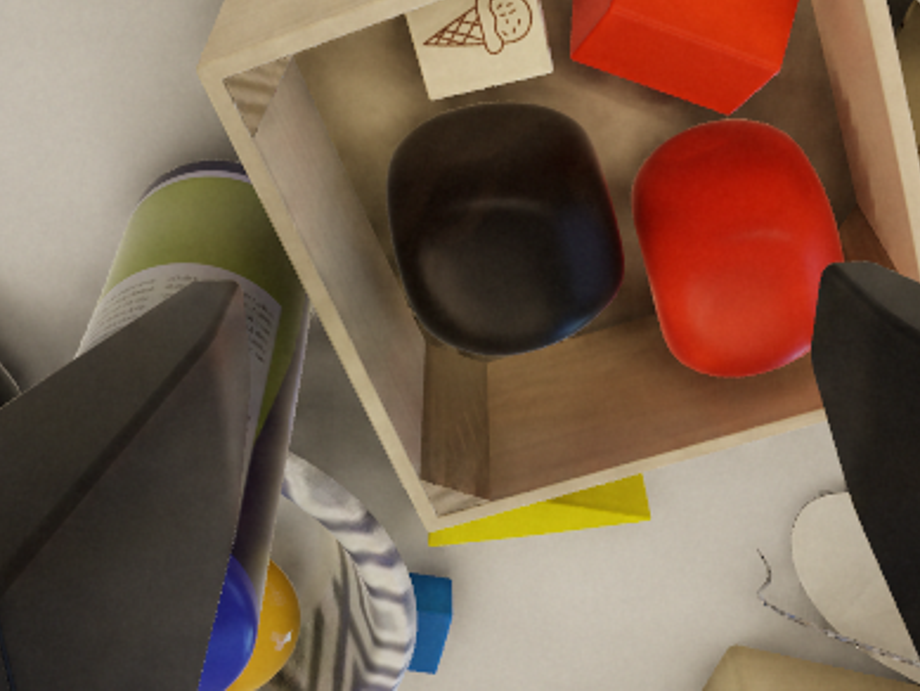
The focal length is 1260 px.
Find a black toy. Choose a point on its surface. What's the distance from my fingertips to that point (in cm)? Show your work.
Where the fingertips would meet: pixel (532, 327), depth: about 11.2 cm
Black toy: pixel (526, 204), depth: about 27.3 cm
Ahead = object depth - fingertip depth = 27.3 - 11.2 = 16.1 cm
Right of the fingertips: about 0.6 cm
Down from the fingertips: about -1.9 cm
Straight-line distance = sqrt(ahead^2 + right^2 + down^2) = sqrt(16.1^2 + 0.6^2 + (-1.9)^2) = 16.2 cm
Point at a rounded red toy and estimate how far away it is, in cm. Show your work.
Location: (736, 287)
Opposite edges: (708, 123), (772, 369)
Span in the image = sqrt((772 - 708)^2 + (369 - 123)^2) = 254 px
Real span: about 6.1 cm
Distance = focal length * real span / span in the image = 1260 * 6.1 / 254 = 30.3 cm
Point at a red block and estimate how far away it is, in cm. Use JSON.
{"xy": [694, 50], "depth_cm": 27.0}
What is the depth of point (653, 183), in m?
0.299
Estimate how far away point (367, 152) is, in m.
0.319
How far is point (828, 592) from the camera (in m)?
0.405
